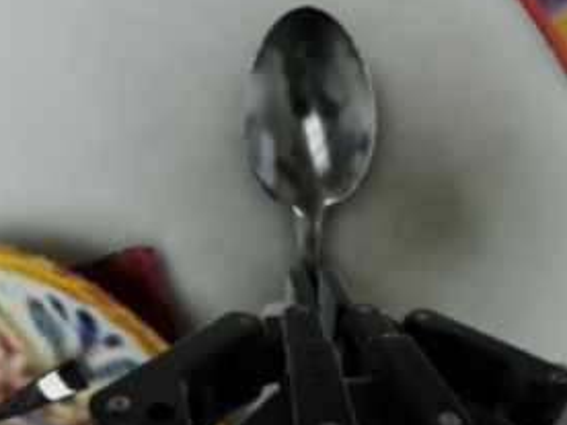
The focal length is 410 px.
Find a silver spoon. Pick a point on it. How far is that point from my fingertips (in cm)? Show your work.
Where the fingertips would meet: pixel (309, 288), depth: about 17.2 cm
Silver spoon: pixel (317, 128), depth: about 16.5 cm
Forward = object depth - fingertip depth = 16.5 - 17.2 = -0.7 cm
Right of the fingertips: about 0.4 cm
Down from the fingertips: about -6.7 cm
Straight-line distance = sqrt(forward^2 + right^2 + down^2) = sqrt((-0.7)^2 + 0.4^2 + (-6.7)^2) = 6.7 cm
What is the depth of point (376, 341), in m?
0.102
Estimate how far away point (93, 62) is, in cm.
18.6
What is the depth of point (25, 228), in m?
0.192
